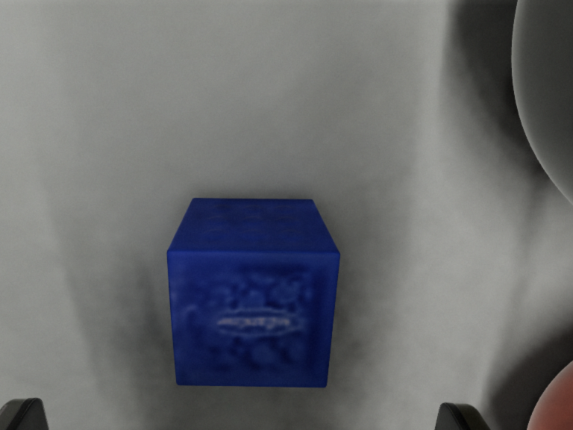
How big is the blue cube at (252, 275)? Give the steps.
Physical size ~ 7.3 cm
Edges: (251, 386), (254, 198)
Size in the image = sqrt((254 - 251)**2 + (386 - 198)**2) = 188 px
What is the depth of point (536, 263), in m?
0.18
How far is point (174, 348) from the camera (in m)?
0.13
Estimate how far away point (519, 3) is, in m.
0.11
